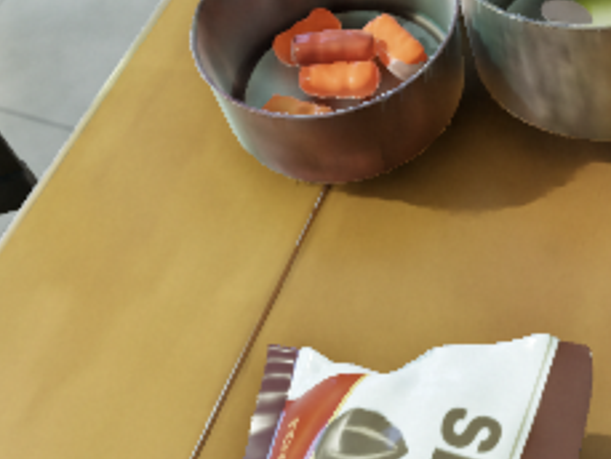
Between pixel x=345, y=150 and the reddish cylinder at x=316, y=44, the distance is 4.1 centimeters.
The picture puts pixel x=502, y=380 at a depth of 20.2 centimeters.
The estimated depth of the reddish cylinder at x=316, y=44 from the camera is 28.9 centimeters.
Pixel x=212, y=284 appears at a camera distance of 27.1 centimeters.
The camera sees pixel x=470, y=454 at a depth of 19.4 centimeters.
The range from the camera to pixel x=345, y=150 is 26.4 centimeters.
